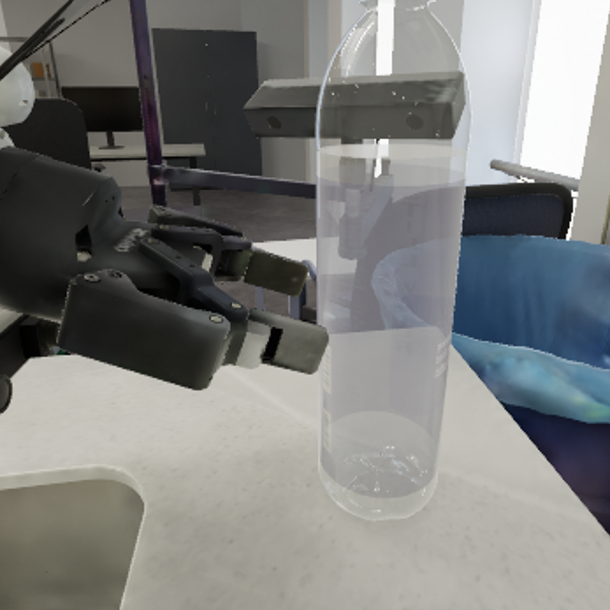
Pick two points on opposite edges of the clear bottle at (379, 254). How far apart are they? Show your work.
True size ≈ 6.8 cm
Opposite edges: (316, 254), (458, 254)
Size in the image = 458 - 316 = 142 px
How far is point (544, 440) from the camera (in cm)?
50.0
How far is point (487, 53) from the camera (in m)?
1.715
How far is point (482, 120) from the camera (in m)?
1.792
